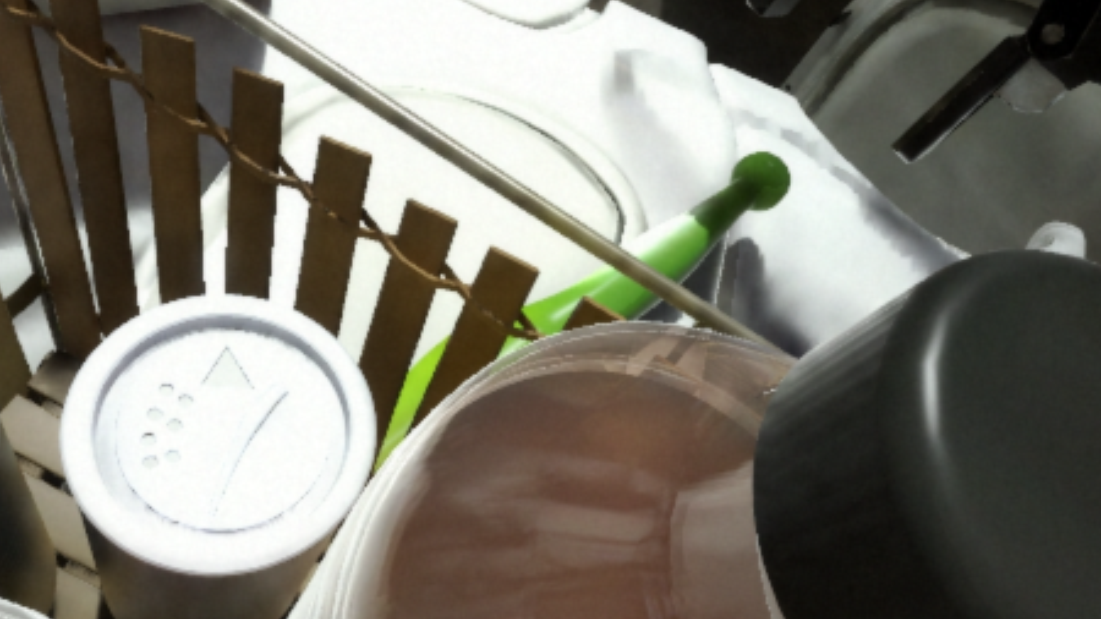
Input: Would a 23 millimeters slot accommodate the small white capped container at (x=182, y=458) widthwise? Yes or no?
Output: No.
